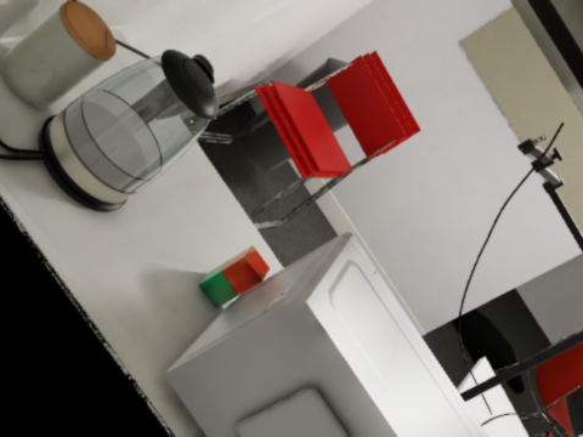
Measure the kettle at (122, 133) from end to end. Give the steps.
True span ≈ 25.1 cm
Edges: (67, 173), (213, 70)
Span in the image = sqrt((213 - 67)^2 + (173 - 70)^2) = 179 px
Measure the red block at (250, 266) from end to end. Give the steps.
True span ≈ 6.7 cm
Edges: (229, 282), (262, 258)
Span in the image = sqrt((262 - 229)^2 + (282 - 258)^2) = 41 px
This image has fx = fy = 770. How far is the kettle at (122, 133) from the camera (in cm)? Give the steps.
Distance = focal length * true span / span in the image = 770 * 25.1 / 179 = 108.0 cm
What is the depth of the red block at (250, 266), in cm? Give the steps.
Distance = focal length * true span / span in the image = 770 * 6.7 / 41 = 125.8 cm
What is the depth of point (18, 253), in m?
0.986
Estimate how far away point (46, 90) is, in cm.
111.3
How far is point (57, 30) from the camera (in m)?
1.066
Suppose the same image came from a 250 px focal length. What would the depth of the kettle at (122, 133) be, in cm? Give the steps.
Distance = focal length * true span / span in the image = 250 * 25.1 / 179 = 35.1 cm
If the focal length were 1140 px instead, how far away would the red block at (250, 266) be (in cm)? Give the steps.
Distance = focal length * true span / span in the image = 1140 * 6.7 / 41 = 186.3 cm
